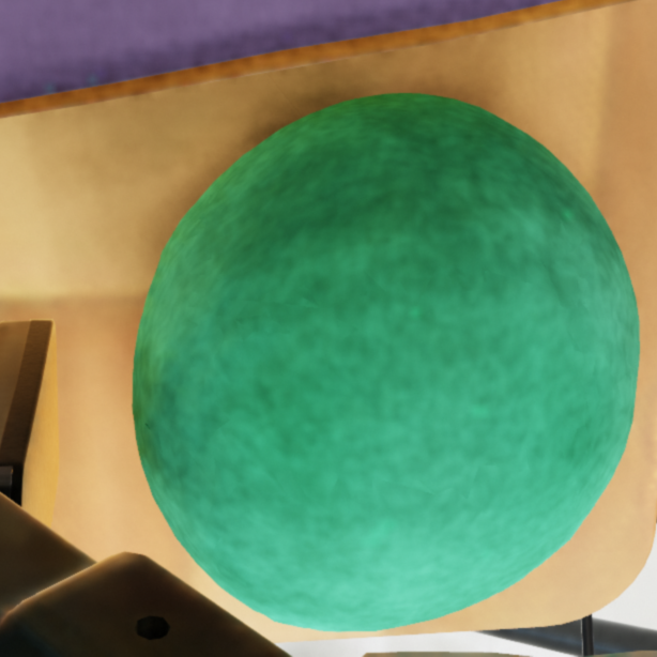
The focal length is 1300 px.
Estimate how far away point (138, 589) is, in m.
0.09
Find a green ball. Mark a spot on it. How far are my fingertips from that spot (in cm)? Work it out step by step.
Where the fingertips would meet: pixel (395, 337), depth ≈ 17.0 cm
Green ball: pixel (378, 445), depth ≈ 13.3 cm
Forward = object depth − fingertip depth = 13.3 − 17.0 = -3.7 cm
Right of the fingertips ≈ -0.7 cm
Down from the fingertips ≈ 0.8 cm
Straight-line distance = √(forward² + right² + down²) = √((-3.7)² + (-0.7)² + 0.8²) = 3.8 cm
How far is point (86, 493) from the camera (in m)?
0.21
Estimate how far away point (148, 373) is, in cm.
15.0
